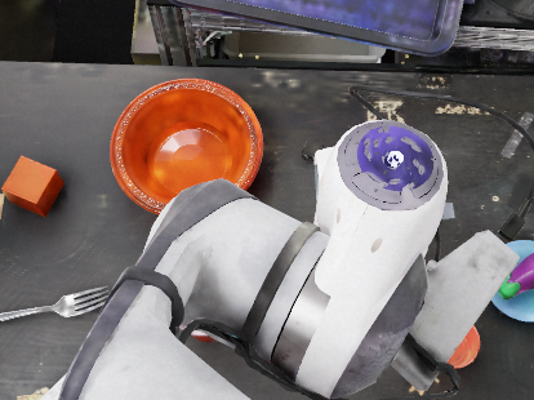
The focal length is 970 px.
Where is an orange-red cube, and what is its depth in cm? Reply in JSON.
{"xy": [41, 185], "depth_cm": 111.0}
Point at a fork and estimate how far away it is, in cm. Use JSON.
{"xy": [70, 307], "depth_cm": 110.0}
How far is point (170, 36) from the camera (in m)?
1.244
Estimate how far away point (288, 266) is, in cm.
60.9
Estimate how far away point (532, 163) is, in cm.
119.1
